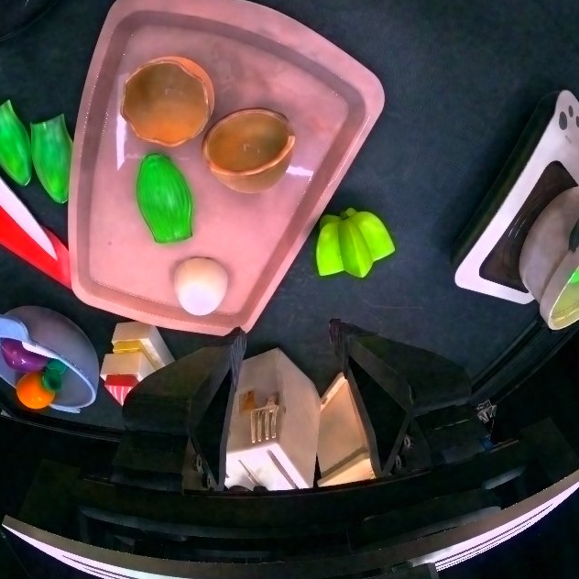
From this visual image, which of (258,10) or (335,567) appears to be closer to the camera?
(335,567)

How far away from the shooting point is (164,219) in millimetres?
161

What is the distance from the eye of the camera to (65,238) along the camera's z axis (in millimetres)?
168

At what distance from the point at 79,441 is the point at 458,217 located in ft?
2.037

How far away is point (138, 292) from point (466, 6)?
0.299m

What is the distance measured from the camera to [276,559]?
0.325 metres

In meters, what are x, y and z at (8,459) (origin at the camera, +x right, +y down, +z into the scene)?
(-0.498, 0.300, 0.293)

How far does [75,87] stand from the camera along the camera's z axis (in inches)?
4.15

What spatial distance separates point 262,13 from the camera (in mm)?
93

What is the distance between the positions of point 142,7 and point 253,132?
0.090 m

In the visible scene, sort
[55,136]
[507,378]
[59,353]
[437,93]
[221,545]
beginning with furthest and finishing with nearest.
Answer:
[507,378] > [59,353] > [437,93] > [55,136] > [221,545]

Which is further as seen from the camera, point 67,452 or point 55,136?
point 67,452

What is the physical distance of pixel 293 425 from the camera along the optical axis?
229 mm

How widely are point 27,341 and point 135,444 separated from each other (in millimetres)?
178

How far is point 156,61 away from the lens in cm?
8.5

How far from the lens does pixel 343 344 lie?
0.129m

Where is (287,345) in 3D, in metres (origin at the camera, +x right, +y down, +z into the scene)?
(-0.002, 0.055, 0.285)
